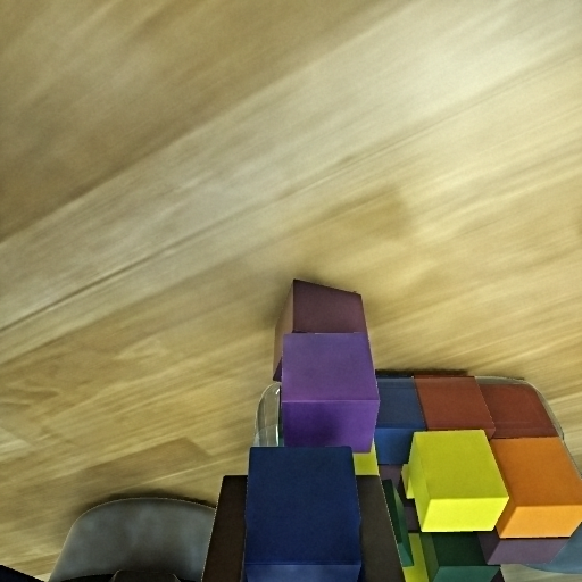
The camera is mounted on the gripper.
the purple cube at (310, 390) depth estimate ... 0.113 meters
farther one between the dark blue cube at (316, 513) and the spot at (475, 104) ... The spot at (475, 104)
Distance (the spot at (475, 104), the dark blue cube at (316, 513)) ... 0.107 meters
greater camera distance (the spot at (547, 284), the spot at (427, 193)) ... The spot at (547, 284)
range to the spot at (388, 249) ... 0.142 meters
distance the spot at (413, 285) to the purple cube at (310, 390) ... 0.061 meters
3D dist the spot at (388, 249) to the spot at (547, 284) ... 0.060 meters
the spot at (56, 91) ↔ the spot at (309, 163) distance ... 0.069 meters
